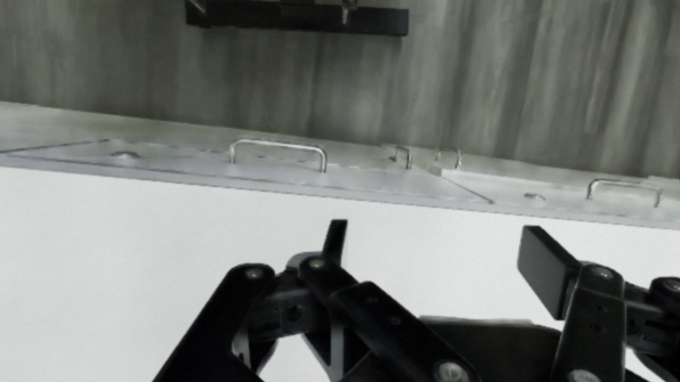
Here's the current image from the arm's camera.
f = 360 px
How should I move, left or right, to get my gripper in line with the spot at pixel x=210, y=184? left
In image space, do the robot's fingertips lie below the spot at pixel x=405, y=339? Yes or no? no
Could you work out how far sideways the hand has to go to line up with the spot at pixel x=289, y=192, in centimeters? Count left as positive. 9.5
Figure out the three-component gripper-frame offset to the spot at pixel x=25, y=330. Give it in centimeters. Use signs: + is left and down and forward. 29.8, 12.2, 7.8
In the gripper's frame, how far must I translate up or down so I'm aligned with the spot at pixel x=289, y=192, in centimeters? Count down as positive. 2.2
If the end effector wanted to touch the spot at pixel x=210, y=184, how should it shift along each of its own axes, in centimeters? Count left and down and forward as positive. 15.6, 1.3, 11.9
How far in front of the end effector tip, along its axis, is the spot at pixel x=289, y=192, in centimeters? 12.4
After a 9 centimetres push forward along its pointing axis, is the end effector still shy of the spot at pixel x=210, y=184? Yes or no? yes
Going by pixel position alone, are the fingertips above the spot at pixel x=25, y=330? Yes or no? yes
